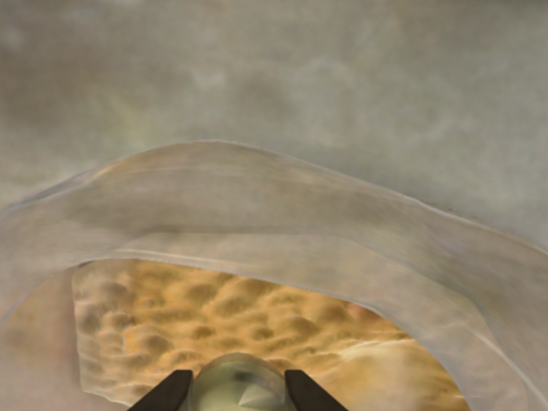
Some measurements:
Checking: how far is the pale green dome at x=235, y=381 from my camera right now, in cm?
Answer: 15.4
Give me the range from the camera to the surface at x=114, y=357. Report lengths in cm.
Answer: 24.6
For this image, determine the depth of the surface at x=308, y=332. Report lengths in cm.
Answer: 23.0
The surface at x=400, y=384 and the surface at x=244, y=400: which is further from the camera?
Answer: surface at x=400, y=384
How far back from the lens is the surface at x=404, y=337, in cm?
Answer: 23.2
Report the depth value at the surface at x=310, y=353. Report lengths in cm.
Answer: 23.7
